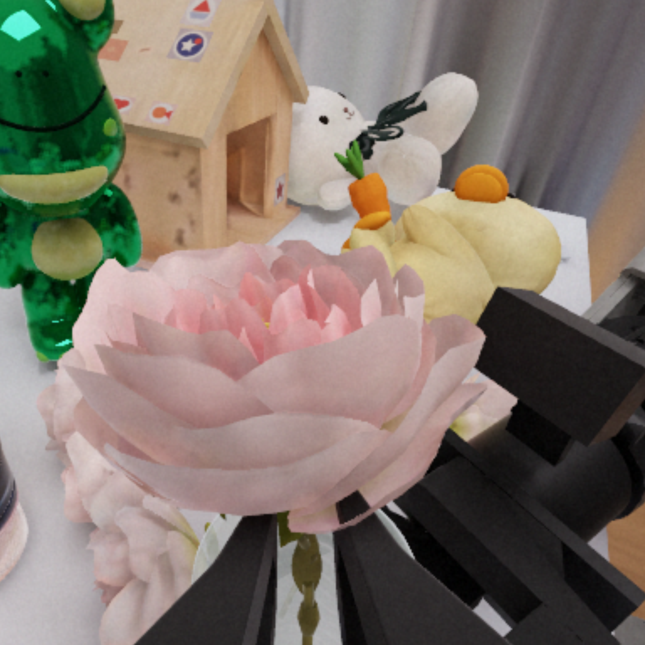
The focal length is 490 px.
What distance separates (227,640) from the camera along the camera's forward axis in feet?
0.190

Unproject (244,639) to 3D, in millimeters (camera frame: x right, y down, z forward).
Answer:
(-10, 39, 60)

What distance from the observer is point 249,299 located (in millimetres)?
130

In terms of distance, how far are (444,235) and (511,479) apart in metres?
0.269

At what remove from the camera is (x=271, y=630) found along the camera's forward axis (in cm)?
9.2

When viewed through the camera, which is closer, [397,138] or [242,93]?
[242,93]

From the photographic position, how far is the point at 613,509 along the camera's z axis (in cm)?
19.9

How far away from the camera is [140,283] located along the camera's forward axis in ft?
0.390

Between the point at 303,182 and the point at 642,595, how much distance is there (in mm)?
586

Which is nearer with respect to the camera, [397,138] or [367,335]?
[367,335]

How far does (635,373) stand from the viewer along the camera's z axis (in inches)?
4.81

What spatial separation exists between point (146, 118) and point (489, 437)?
0.394 metres

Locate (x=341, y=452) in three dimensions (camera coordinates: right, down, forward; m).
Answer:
(0.003, 0.020, 0.077)

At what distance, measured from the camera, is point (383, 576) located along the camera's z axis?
6.8 cm

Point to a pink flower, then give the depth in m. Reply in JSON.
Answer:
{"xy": [309, 365], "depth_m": 0.078}

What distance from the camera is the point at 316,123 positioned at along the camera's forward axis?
632 mm

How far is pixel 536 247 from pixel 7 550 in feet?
1.477
